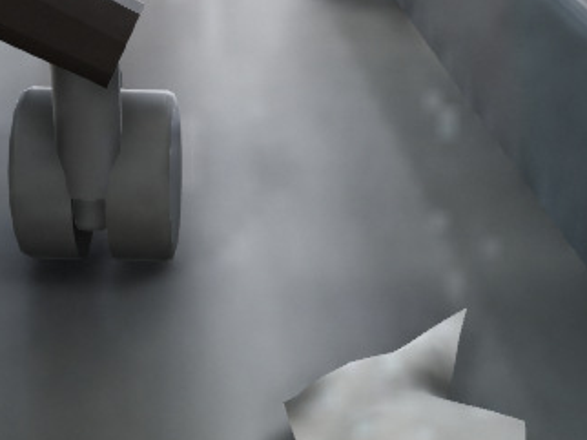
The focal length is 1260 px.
(1) the depth at the point at column 436, row 31? Reply in plain English.
Solution: Along the camera's viewing axis, the point at column 436, row 31 is 63.1 cm out.
(2) For the point at column 86, row 95 and the point at column 378, row 400, whose distance to the camera is larger? Reply in plain English.
Solution: Between the point at column 86, row 95 and the point at column 378, row 400, the object deeper in the scene is the point at column 86, row 95.
(3) In three-dimensional space, how far apart are the point at column 86, row 95 and the point at column 28, row 183? Reply in plain English.
Solution: The 3D distance between the point at column 86, row 95 and the point at column 28, row 183 comes to 3.4 cm.
